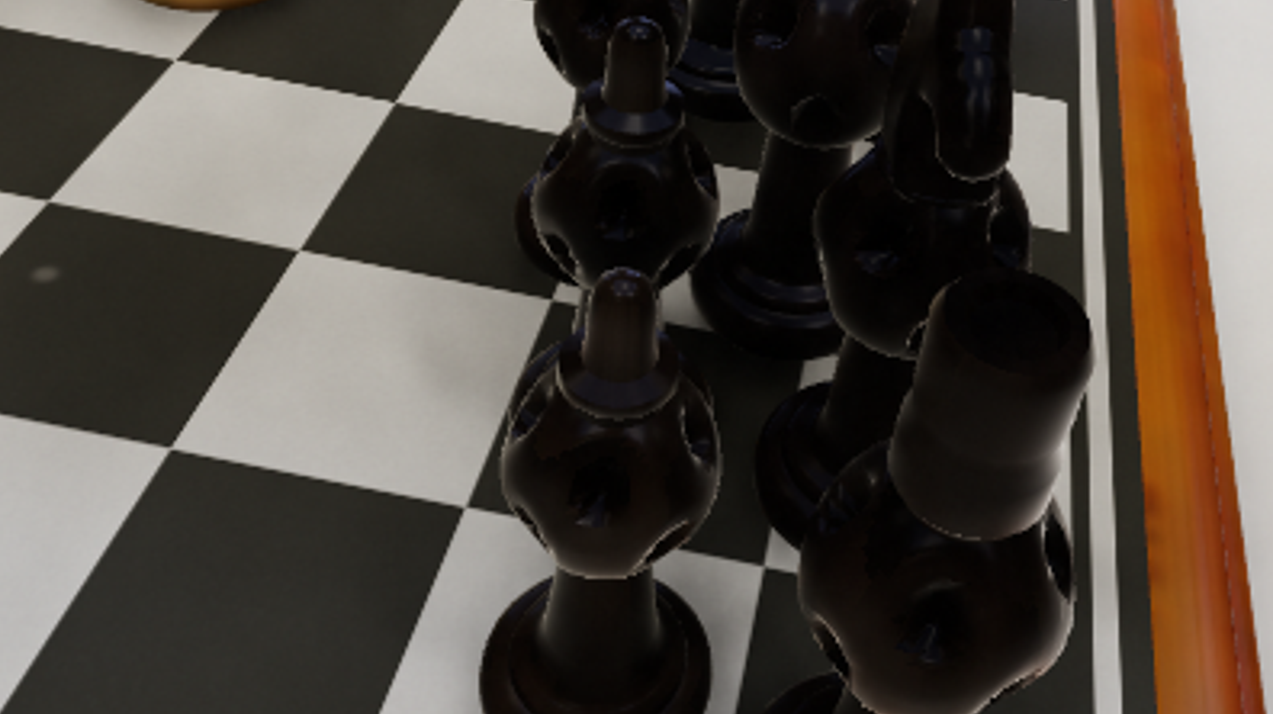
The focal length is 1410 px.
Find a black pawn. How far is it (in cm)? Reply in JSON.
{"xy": [628, 648], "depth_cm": 15.3}
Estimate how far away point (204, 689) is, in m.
0.160
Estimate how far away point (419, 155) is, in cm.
23.7
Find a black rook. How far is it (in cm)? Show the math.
Pixel: (969, 612)
Edge pixels: (833, 484), (1073, 551)
Apparent span = √((1073 - 833)² + (551 - 484)²) = 249 px
True span ≈ 2.3 cm
Depth = focal length · true span / apparent span = 1410 · 2.3 / 249 = 13.0 cm
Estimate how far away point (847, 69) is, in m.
0.181
